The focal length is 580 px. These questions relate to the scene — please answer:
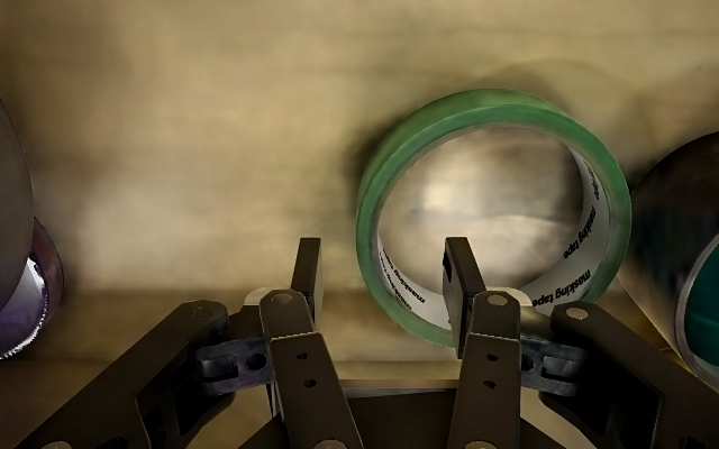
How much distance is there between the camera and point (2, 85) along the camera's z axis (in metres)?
0.197

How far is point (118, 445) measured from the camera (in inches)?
4.12

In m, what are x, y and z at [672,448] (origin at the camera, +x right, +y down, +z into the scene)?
(0.055, 0.039, 0.101)

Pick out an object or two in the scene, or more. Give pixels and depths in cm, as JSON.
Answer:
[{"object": "green tape roll", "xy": [594, 275], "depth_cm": 19.8}]

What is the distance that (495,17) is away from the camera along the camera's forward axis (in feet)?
0.615

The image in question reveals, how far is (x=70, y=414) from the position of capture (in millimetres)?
109

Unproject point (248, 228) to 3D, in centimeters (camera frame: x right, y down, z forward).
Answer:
(-4.2, 0.1, 21.9)

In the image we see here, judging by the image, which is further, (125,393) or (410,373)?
(410,373)

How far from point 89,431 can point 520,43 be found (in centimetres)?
16.5

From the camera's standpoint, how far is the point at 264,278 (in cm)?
22.8

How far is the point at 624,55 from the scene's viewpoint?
0.632 feet

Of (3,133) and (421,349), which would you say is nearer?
(3,133)

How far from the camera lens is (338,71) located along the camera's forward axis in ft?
0.639

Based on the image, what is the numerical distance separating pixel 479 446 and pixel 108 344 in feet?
0.628

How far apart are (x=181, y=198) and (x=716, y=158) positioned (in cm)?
18.4

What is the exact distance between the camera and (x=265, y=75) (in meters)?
0.195

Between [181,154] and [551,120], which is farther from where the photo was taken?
[181,154]

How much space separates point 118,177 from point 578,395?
168 mm
